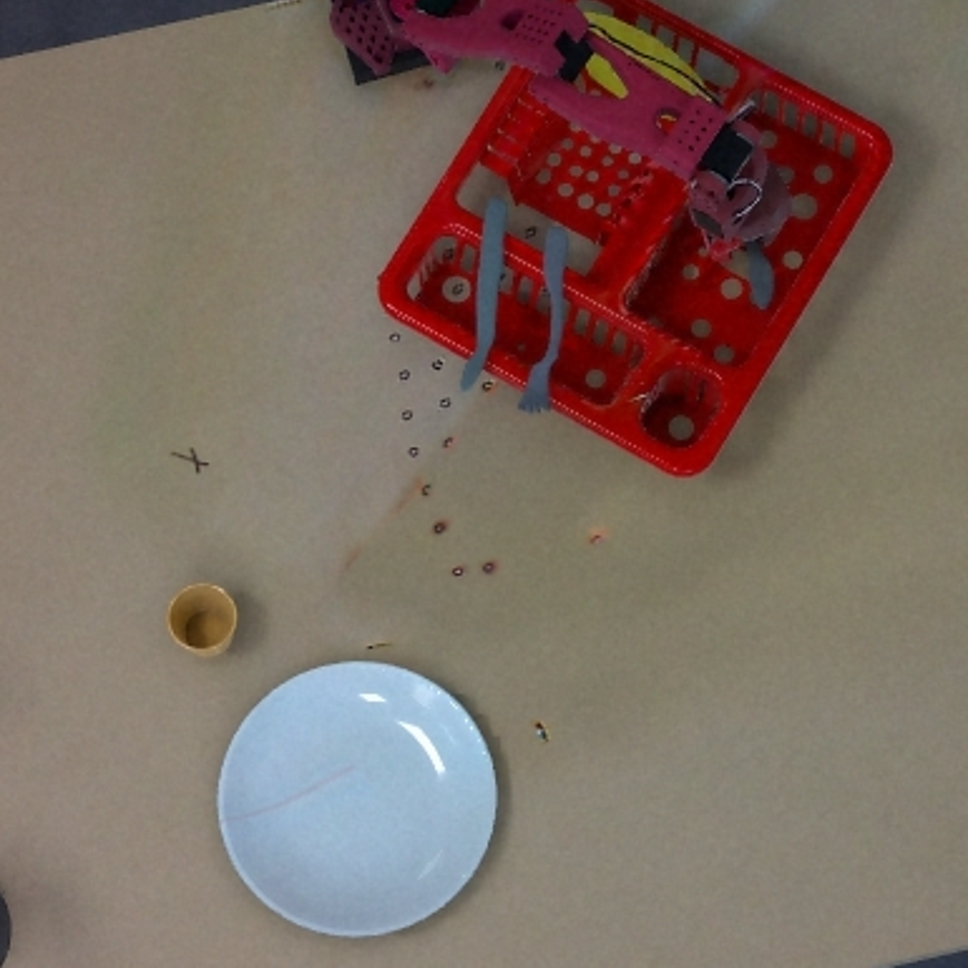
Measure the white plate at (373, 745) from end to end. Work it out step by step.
Real span ~ 19.6 cm
Edge pixels: (219, 799), (497, 799)
Span in pixels = 497 - 219 = 278 px
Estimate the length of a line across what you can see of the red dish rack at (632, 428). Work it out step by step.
Real span ~ 27.6 cm
Edge pixels: (474, 125), (799, 320)
Span in pixels = sqrt((799 - 474)**2 + (320 - 125)**2) = 379 px
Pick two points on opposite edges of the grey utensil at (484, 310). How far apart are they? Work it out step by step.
Real span ~ 14.2 cm
Edge pixels: (474, 384), (501, 198)
Span in pixels = sqrt((501 - 474)**2 + (384 - 198)**2) = 188 px
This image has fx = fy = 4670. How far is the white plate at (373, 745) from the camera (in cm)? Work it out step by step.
Distance from the camera = focal length * real span / span in pixels = 4670 * 19.6 / 278 = 329.3 cm
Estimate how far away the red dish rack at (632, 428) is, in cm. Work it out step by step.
Distance from the camera = focal length * real span / span in pixels = 4670 * 27.6 / 379 = 340.1 cm
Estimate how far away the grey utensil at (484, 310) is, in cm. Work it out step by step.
Distance from the camera = focal length * real span / span in pixels = 4670 * 14.2 / 188 = 352.7 cm
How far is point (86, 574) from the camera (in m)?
3.367
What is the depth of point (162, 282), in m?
3.423
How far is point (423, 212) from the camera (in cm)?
336.8
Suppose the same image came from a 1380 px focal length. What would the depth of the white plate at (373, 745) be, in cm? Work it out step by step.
Distance from the camera = focal length * real span / span in pixels = 1380 * 19.6 / 278 = 97.3 cm
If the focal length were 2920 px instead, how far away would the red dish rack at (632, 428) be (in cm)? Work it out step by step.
Distance from the camera = focal length * real span / span in pixels = 2920 * 27.6 / 379 = 212.6 cm
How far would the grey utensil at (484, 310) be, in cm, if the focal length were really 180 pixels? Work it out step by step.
Distance from the camera = focal length * real span / span in pixels = 180 * 14.2 / 188 = 13.6 cm
